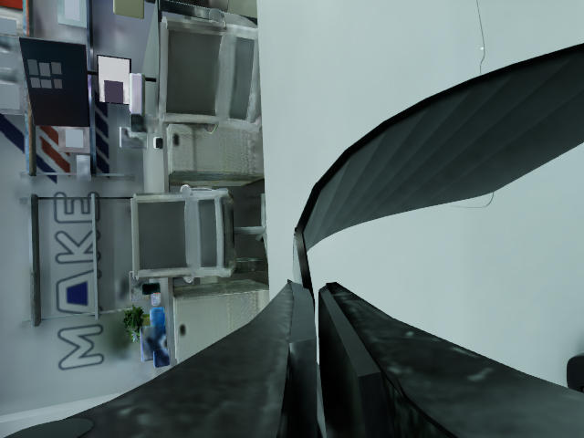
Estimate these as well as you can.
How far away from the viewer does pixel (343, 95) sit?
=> 63.3 centimeters
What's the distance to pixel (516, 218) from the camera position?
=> 37.4 centimeters
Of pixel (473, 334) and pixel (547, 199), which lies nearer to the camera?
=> Pixel (547, 199)
